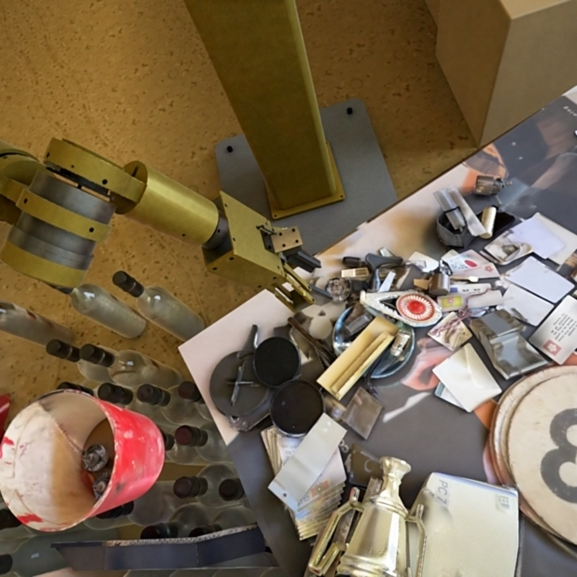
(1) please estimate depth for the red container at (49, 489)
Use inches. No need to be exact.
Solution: ~26 in
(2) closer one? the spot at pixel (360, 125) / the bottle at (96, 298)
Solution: the bottle at (96, 298)
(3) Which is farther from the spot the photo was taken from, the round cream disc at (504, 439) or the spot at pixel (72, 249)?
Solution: the round cream disc at (504, 439)
